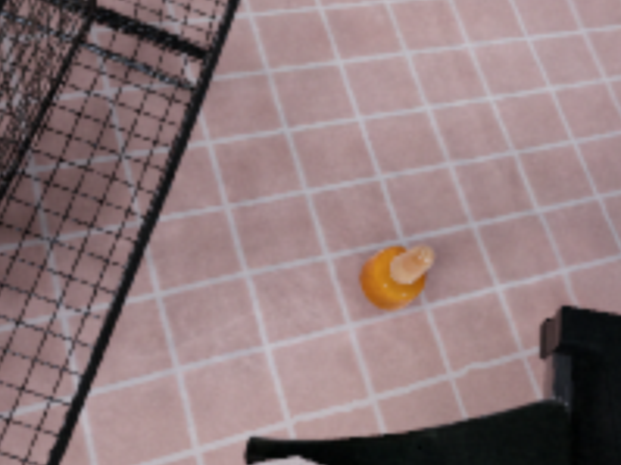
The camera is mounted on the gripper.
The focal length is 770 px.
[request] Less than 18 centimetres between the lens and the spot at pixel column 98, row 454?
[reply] no
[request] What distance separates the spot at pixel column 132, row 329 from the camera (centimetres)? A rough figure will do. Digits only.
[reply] 38
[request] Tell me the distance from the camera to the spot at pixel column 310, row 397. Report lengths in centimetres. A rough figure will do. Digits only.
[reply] 39
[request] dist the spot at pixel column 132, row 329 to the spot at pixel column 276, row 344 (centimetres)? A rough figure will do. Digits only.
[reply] 7
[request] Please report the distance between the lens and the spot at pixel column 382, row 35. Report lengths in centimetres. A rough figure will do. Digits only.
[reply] 49
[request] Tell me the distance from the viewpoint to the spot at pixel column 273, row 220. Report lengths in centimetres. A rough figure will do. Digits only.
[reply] 42
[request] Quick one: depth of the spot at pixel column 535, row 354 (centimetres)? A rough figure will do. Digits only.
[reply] 44
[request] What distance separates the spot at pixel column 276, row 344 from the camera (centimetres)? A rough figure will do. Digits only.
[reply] 40
